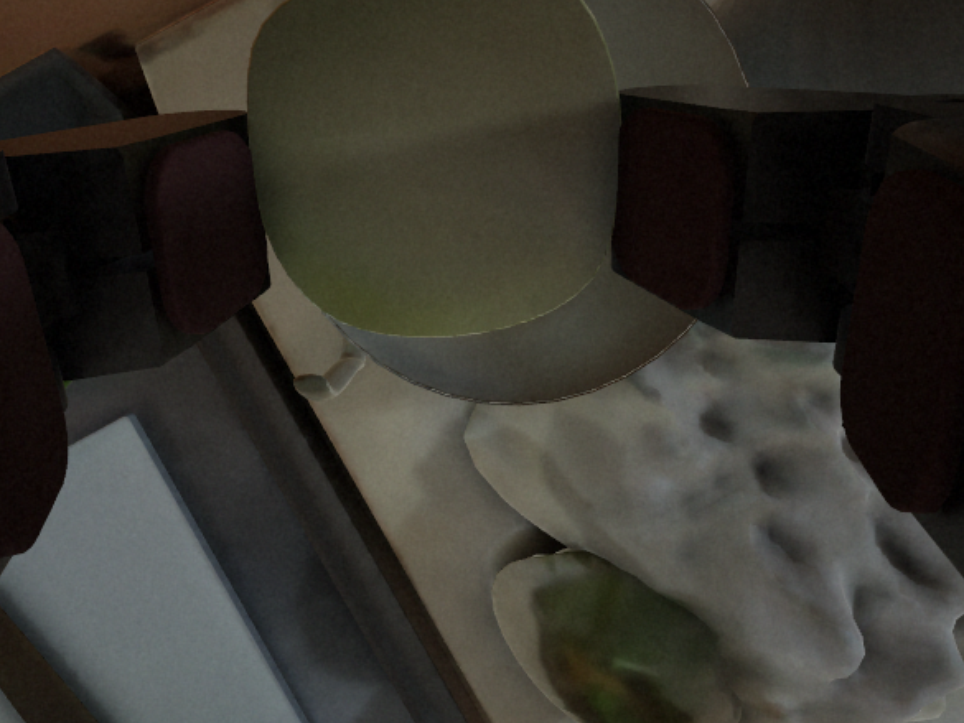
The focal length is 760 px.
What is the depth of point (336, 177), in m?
0.134
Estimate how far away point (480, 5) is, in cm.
12.5
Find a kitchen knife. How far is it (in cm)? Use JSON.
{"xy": [14, 677], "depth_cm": 39.8}
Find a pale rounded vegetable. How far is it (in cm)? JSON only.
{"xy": [496, 81], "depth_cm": 12.9}
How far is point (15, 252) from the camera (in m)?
0.077
